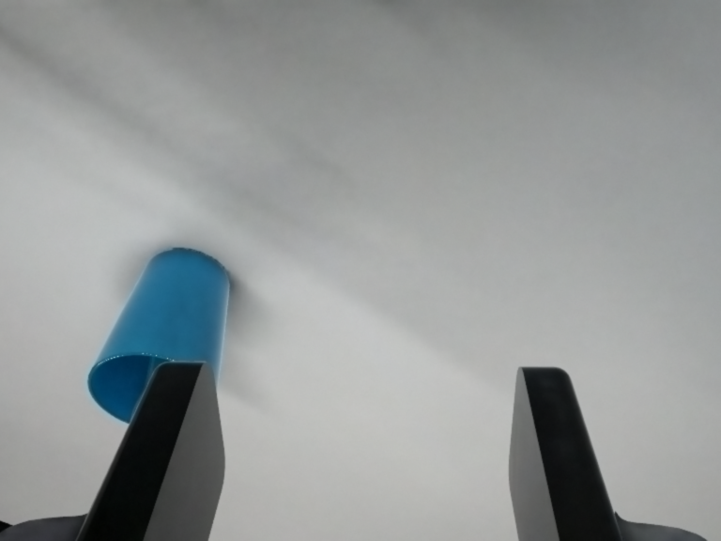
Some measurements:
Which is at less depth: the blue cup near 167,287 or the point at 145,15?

point at 145,15

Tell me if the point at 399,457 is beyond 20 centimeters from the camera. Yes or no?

Yes.

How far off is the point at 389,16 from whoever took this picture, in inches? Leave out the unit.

8.8

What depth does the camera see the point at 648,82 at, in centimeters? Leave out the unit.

23.3

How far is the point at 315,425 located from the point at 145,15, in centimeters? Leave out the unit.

19.9

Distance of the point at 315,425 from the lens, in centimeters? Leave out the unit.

36.2

